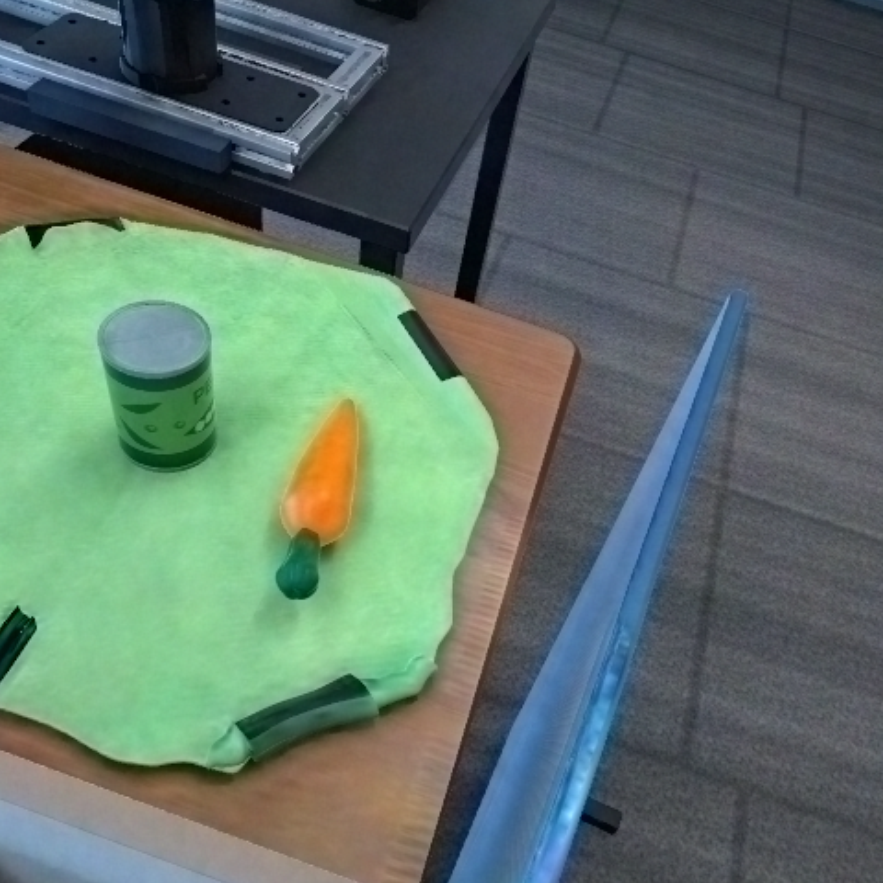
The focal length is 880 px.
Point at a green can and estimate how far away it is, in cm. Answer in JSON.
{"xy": [153, 396], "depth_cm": 35.2}
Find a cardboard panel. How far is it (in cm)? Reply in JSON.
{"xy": [4, 801], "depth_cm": 14.5}
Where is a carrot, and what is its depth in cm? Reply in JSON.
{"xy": [309, 492], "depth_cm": 35.9}
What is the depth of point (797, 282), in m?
1.838
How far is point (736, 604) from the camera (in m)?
1.291
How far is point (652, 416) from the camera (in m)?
1.510
